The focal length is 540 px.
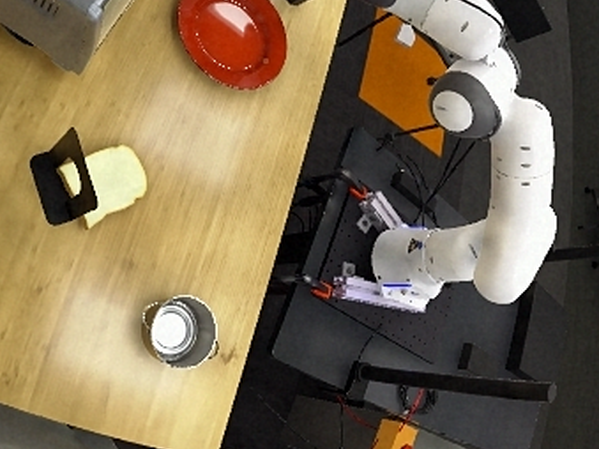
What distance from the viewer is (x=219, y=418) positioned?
923 millimetres

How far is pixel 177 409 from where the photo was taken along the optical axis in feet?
2.865

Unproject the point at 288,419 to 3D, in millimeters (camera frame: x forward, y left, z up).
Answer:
(1937, 33, -739)

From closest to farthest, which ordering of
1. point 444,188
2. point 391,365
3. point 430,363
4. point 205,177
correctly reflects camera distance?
point 205,177
point 391,365
point 430,363
point 444,188

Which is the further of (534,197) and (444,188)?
(444,188)

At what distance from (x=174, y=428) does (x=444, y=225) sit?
36.91 inches

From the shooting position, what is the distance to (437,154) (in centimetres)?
268.7

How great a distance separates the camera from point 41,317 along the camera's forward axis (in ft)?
2.453

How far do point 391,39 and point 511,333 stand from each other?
5.287 ft

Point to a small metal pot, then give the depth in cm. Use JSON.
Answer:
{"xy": [186, 322], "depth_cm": 90.2}

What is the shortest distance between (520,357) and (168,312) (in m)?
1.192

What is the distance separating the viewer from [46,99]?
0.784m

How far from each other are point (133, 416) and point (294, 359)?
1.297ft

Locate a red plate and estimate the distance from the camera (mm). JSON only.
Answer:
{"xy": [228, 23], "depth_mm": 1025}

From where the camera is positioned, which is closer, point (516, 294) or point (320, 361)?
point (516, 294)

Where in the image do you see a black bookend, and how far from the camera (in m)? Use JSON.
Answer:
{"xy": [55, 211], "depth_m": 0.778}

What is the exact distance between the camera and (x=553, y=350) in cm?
171.7

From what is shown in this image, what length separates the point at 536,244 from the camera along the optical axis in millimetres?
879

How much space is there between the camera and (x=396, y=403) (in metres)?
1.290

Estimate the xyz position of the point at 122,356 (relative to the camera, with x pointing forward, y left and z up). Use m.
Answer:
(0.824, 0.286, -0.217)
